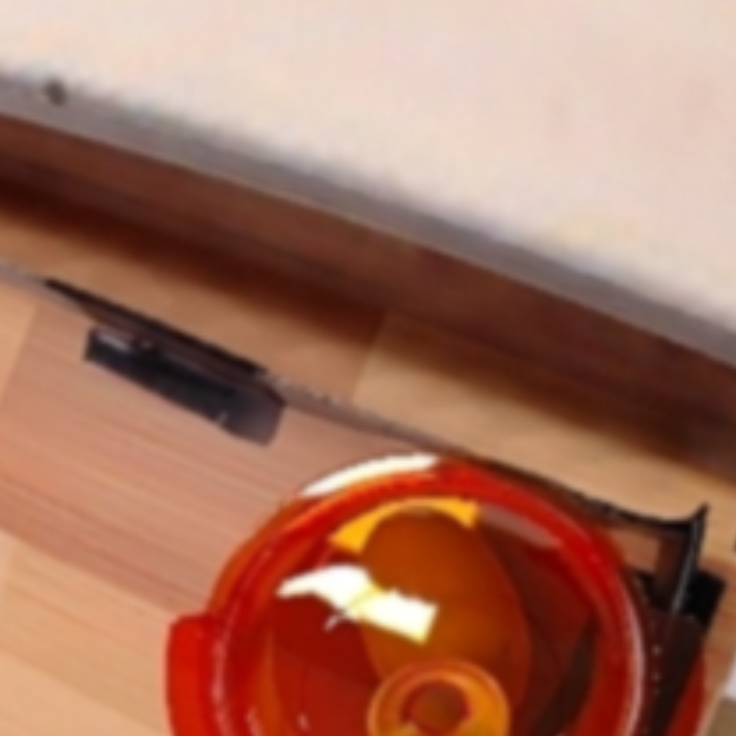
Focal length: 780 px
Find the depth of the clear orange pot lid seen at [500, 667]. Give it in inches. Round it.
5 inches
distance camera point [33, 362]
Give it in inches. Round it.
8 inches
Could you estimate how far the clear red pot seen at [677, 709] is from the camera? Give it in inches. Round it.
5 inches
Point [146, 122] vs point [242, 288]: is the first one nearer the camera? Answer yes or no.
Yes
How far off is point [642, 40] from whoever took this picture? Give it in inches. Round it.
2 inches
